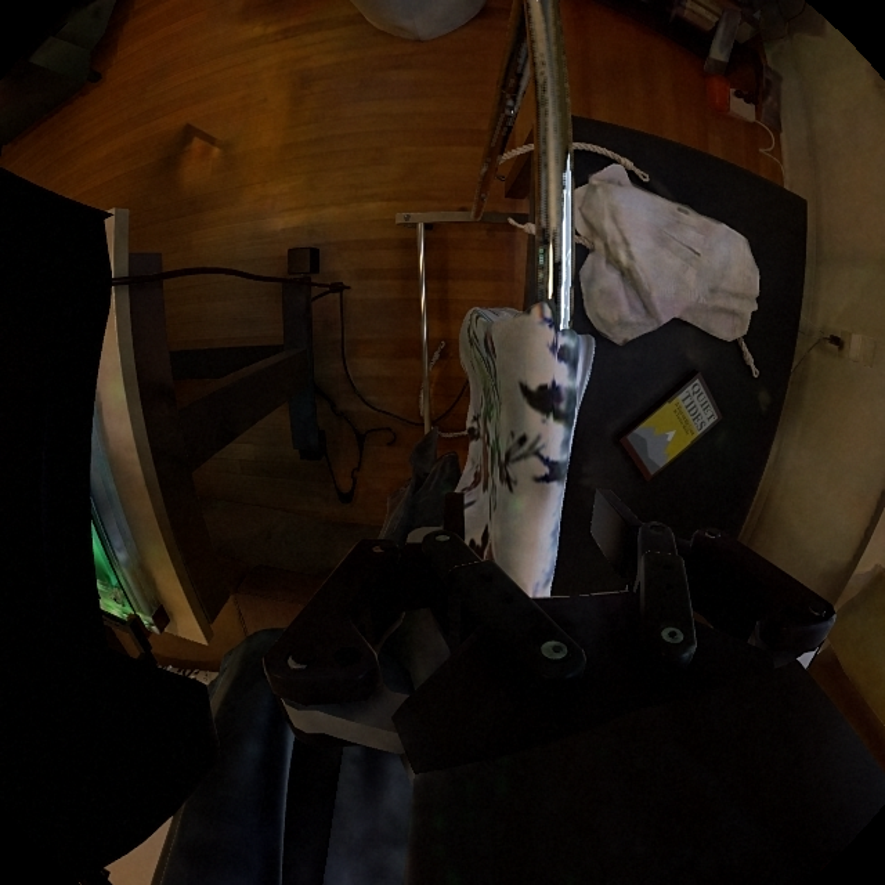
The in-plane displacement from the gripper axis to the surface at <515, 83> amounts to 0.4 inches right and 10.4 inches up.
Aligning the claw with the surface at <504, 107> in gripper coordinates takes 0.3 inches right and 10.7 inches up.
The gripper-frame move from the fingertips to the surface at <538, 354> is 0.1 inches right, 2.5 inches up and 0.5 inches forward.
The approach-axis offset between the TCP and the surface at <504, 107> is 5.8 inches.
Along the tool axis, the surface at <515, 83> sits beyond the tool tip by 4.1 inches.
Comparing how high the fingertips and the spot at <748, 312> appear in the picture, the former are lower.
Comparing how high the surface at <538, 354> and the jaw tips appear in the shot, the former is higher.
